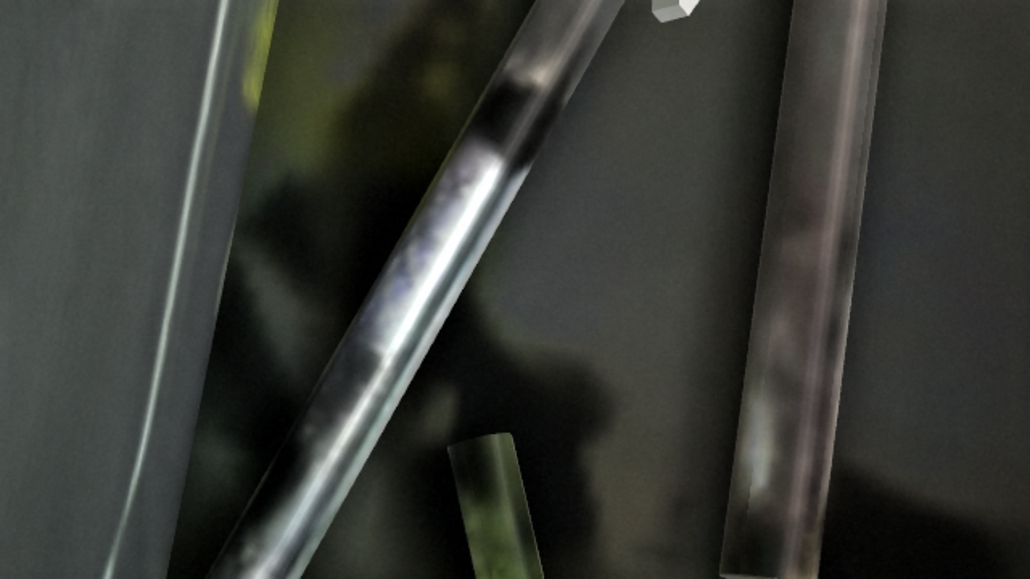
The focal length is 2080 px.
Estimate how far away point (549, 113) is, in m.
0.309
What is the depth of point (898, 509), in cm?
30.7
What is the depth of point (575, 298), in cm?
31.3
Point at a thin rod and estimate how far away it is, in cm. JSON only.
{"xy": [506, 536], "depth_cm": 29.5}
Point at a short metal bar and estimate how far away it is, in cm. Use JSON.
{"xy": [821, 147], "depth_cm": 30.4}
